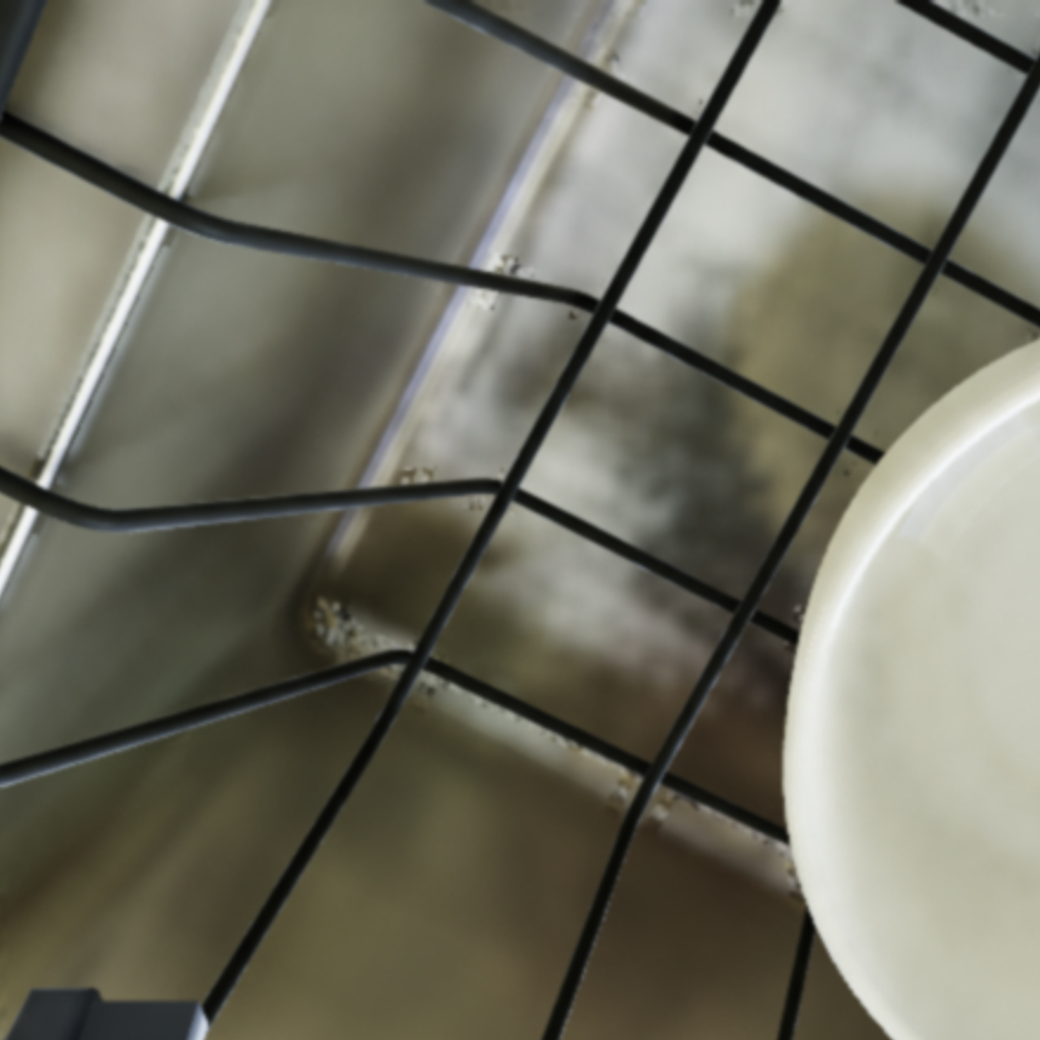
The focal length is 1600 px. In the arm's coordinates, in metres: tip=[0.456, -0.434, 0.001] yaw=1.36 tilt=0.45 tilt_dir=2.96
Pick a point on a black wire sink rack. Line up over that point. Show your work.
Black wire sink rack: at (15, 43)
Spot straight below the gripper: (758, 601)
Gap right in the picture ≈ -0.062 m
Gap up in the picture ≈ 0.071 m
Picture right, in the arm's axes = (cos(yaw), sin(yaw)) = (cos(1.36), sin(1.36)) = (0.209, 0.978)
Picture up, in the arm's axes = (-sin(yaw), cos(yaw)) = (-0.978, 0.209)
Move = gap right × picture right + gap up × picture up = -0.062 × (0.209, 0.978) + 0.071 × (-0.978, 0.209) = (-0.082, -0.046) m
New position = tip + move = (0.456, -0.434) + (-0.082, -0.046) = (0.374, -0.480) m
Distance to move = √((-0.082)² + (-0.046)²) = 0.094 m
Lined up to begin with (within 0.02 m)? 0.094 ≥ 0.02, so no
